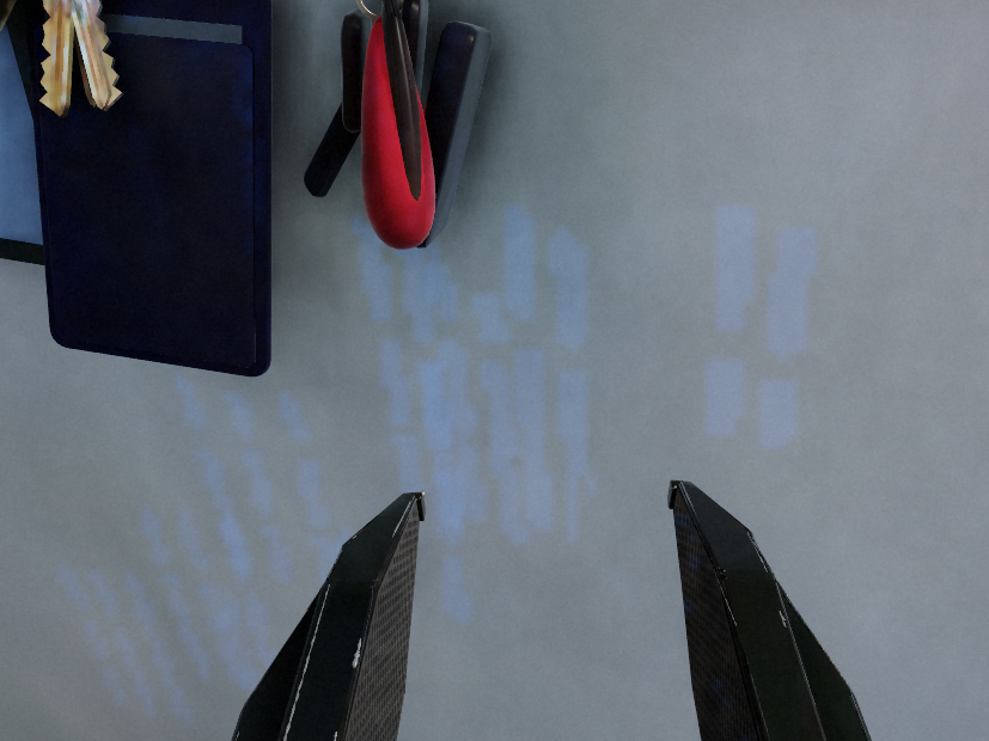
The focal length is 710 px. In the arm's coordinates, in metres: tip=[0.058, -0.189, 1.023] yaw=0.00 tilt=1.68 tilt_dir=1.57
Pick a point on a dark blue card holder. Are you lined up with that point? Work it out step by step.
Dark blue card holder: pixel (168, 165)
Where the gripper would land if lowered vertically: below the image
Gap right in the image ≈ -0.104 m
Gap up in the image ≈ 0.097 m
Image right, in the arm's axes = (cos(yaw), sin(yaw)) = (cos(0.00), sin(0.00)) = (1.000, 0.000)
Image up, in the arm's axes = (-sin(yaw), cos(yaw)) = (0.000, 1.000)
Move = gap right × image right + gap up × image up = -0.104 × (1.000, 0.000) + 0.097 × (0.000, 1.000) = (-0.104, 0.097) m
Goal = tip + move = (0.058, -0.189) + (-0.104, 0.097) = (-0.046, -0.092) m
Distance to move = √((-0.104)² + 0.097²) = 0.142 m
Lined up (within 0.02 m)? 0.142 ≥ 0.02, so no
